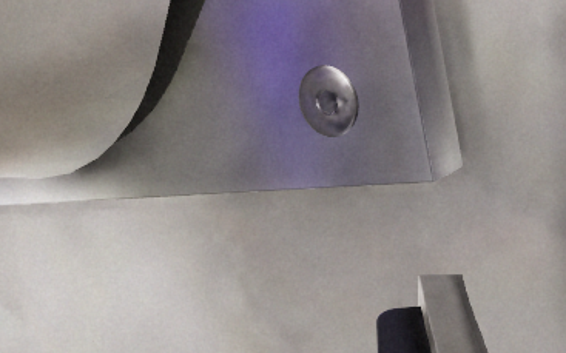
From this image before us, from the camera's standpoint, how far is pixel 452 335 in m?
0.14

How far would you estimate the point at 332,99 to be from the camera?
25.0 cm

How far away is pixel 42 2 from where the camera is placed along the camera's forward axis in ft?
0.75

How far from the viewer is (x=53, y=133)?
0.874 feet

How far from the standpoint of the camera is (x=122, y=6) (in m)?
0.25

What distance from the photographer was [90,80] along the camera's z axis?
257 mm
